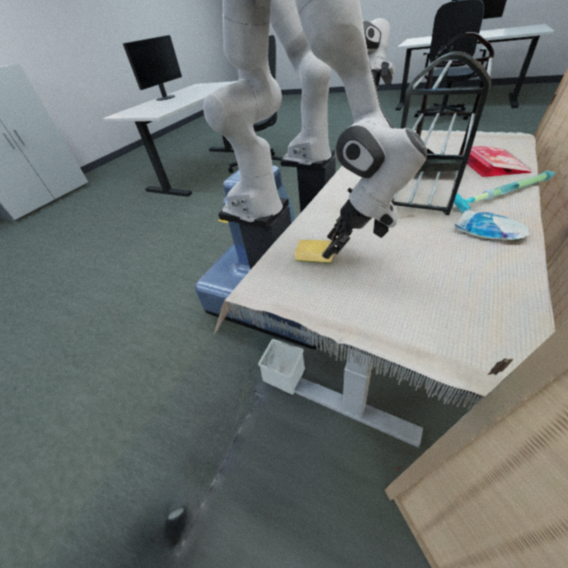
Q1. Work out whether the point at <521, 214> or the red desk calendar @ <495, 163> is the more distant one.
A: the red desk calendar @ <495, 163> B: the point at <521, 214>
A1. A

Q2. Okay, the yellow sponge @ <307, 251> versus the whitish storage box @ <281, 354>: which one's closer to the camera?
A: the whitish storage box B: the yellow sponge
A2. B

Q3. How far does the shoe rack @ <482, 70> lie from the point of view of this shot?
A: 696 mm B: 1151 mm C: 421 mm
A3. A

